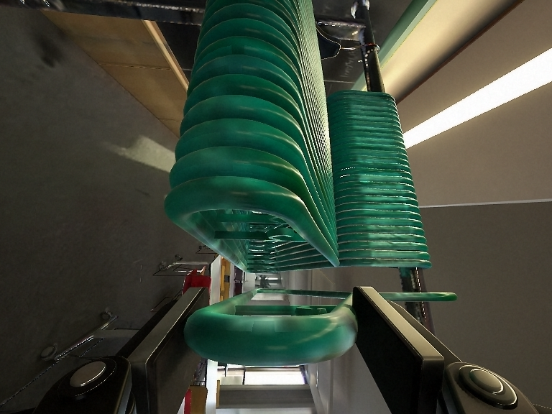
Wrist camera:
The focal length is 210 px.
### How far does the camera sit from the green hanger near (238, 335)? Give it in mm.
42

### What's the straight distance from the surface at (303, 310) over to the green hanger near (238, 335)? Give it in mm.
53

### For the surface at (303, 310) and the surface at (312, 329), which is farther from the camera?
surface at (303, 310)

